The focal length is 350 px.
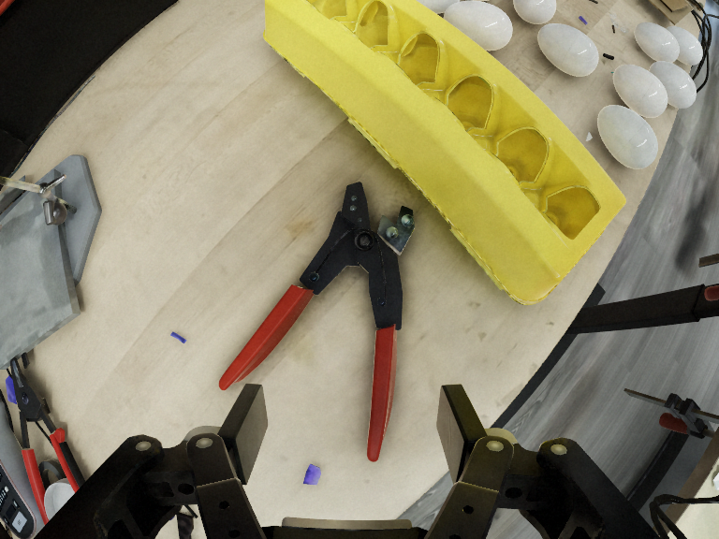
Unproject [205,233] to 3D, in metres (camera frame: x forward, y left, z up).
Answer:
(0.243, 0.114, 0.027)

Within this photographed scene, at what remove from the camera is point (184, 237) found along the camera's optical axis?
0.798 feet

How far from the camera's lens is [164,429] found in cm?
21.8

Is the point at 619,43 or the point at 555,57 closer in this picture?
the point at 555,57

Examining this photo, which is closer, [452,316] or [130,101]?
[452,316]

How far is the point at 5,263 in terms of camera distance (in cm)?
22.7

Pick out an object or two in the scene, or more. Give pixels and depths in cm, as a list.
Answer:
- loose white egg [578,58]: 22.6 cm
- yellow egg tray [380,81]: 18.2 cm

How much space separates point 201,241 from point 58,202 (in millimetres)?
144

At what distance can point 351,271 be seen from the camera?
0.23 meters

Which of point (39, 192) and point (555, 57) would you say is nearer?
point (39, 192)

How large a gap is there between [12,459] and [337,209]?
1.305 ft

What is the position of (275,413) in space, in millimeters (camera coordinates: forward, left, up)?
(219, 56, -97)

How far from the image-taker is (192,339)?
230 millimetres

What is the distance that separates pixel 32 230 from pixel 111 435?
0.20m

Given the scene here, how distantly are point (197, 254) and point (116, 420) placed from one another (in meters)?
0.16

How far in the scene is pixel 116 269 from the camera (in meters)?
0.24

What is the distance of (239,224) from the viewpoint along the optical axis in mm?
243

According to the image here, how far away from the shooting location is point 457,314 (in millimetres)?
227
